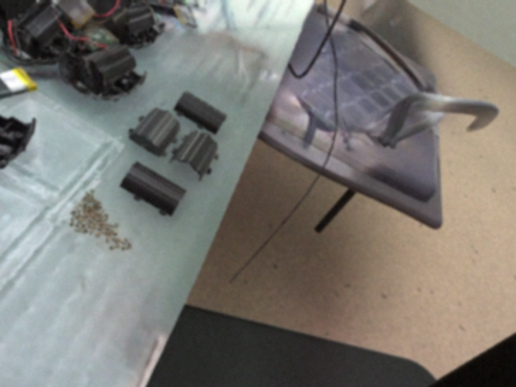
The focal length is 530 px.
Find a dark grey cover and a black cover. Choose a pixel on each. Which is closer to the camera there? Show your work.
Dark grey cover: pixel (153, 141), depth: about 36.1 cm
Black cover: pixel (186, 104), depth: about 40.3 cm
Compare the depths: 36.1 < 40.3
Closer to the camera: dark grey cover
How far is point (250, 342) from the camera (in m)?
0.828
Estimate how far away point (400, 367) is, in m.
0.927
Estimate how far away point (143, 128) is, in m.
0.365
